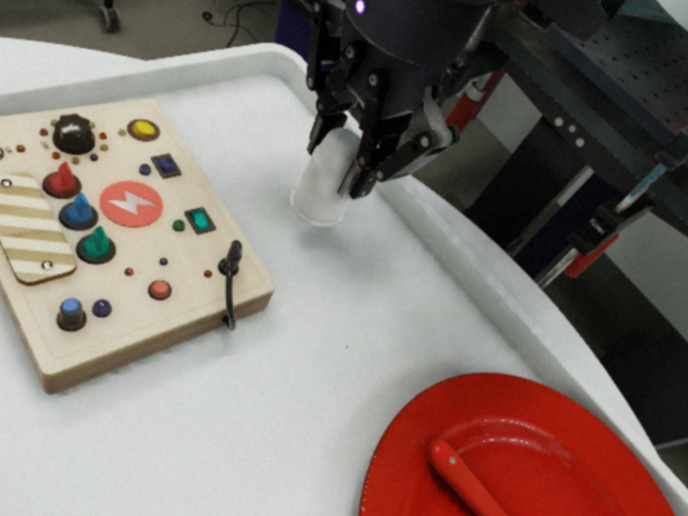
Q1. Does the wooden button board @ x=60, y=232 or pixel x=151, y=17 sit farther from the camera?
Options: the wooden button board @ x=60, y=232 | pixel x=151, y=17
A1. pixel x=151, y=17

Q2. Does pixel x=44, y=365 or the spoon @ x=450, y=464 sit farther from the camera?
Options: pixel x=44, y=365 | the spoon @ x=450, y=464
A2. the spoon @ x=450, y=464

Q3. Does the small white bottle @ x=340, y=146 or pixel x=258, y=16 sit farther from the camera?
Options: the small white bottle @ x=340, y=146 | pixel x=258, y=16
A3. pixel x=258, y=16

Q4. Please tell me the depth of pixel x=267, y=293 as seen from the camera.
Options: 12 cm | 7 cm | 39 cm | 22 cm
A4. 39 cm

